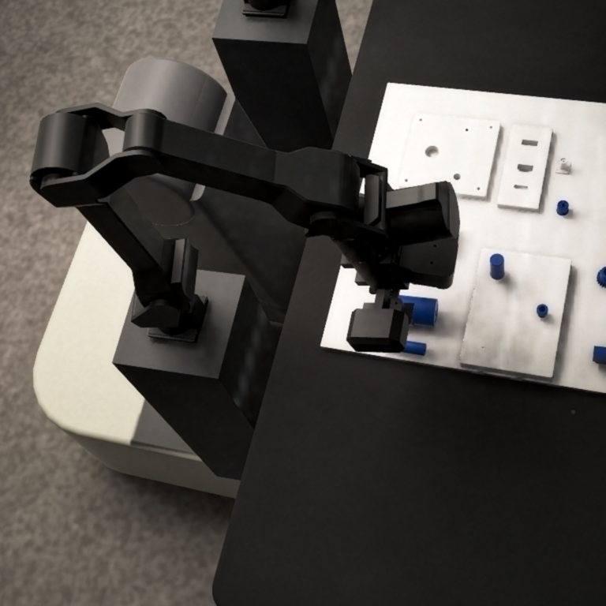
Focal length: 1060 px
- further back: the spot at 430,43 or the spot at 391,267: The spot at 430,43.
- depth at the spot at 419,458: 1.19 metres.
- line length the spot at 430,43 to the spot at 24,505: 1.27 metres.
